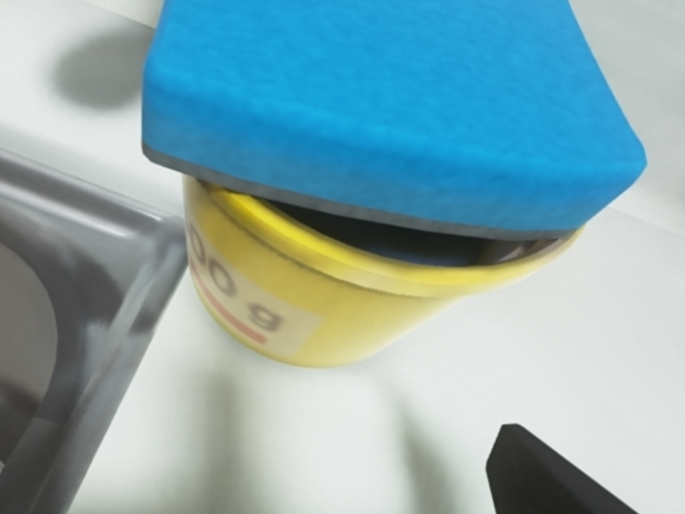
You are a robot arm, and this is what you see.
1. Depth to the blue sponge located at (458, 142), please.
3.6 inches
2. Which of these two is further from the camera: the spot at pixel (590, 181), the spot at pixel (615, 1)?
The spot at pixel (615, 1)
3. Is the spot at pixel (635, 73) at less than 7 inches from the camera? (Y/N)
N
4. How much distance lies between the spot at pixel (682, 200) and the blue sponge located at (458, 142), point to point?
9.8 inches
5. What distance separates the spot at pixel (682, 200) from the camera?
11.4 inches
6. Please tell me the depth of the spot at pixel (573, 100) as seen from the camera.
4.4 inches
